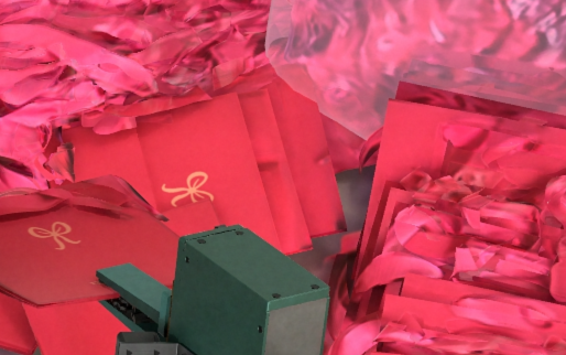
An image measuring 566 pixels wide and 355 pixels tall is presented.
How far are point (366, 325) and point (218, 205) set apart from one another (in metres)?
0.170

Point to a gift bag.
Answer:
(293, 127)

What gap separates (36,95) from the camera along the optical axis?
2.338 meters

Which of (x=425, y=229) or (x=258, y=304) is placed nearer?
(x=258, y=304)

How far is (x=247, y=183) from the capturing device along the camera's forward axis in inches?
91.57

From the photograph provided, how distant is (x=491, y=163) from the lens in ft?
7.490

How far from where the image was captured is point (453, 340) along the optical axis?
7.169ft

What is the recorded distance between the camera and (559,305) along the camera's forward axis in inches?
86.47

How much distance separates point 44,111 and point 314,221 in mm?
199

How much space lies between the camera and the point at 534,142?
2.285 metres

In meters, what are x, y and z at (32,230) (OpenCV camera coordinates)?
(-0.153, 0.033, 2.099)

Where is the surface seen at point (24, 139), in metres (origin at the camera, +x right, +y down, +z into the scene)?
(-0.176, -0.026, 2.341)

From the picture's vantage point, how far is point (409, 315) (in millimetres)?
2194

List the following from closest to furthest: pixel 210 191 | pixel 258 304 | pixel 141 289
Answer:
pixel 258 304, pixel 141 289, pixel 210 191

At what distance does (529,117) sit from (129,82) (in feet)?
0.900

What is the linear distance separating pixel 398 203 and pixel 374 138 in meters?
0.110

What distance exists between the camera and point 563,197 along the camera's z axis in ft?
7.374

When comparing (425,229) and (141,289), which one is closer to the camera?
(141,289)
